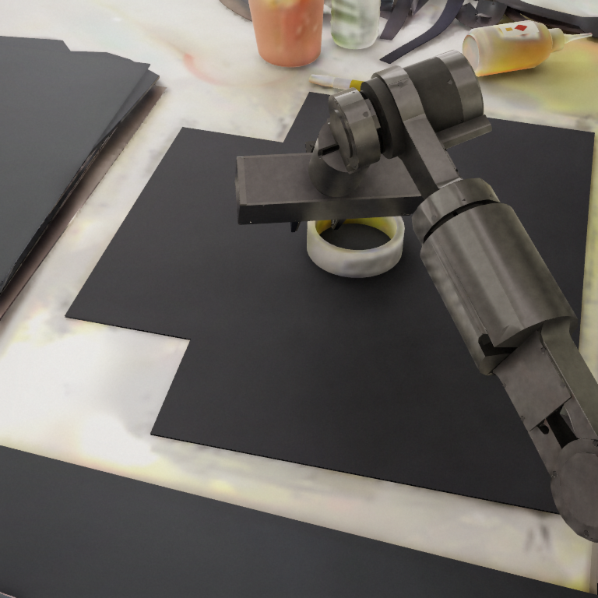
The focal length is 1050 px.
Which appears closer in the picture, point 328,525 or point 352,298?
point 328,525

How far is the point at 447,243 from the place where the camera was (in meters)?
0.695

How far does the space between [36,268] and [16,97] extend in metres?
0.313

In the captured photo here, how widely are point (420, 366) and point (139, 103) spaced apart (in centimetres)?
56.2

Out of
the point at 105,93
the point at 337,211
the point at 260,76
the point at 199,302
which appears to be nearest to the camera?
the point at 337,211

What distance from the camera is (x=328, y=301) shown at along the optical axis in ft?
3.427

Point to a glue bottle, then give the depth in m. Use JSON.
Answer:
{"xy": [510, 54], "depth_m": 1.366}

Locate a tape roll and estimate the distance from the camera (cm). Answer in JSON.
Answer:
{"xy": [353, 267], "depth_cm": 106.4}

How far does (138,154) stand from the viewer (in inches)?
48.94

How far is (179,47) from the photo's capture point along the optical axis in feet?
4.749

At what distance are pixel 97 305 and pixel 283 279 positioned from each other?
18.6 centimetres

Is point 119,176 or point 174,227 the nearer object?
point 174,227

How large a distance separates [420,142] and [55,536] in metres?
0.412

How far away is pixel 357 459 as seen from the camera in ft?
2.922

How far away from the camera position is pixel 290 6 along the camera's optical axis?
1.345 m

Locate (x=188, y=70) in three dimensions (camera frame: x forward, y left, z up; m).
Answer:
(1.398, 0.146, 0.303)

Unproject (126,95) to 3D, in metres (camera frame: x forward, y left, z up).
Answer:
(1.299, 0.213, 0.251)

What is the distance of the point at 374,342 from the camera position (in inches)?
39.38

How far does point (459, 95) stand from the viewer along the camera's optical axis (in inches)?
29.66
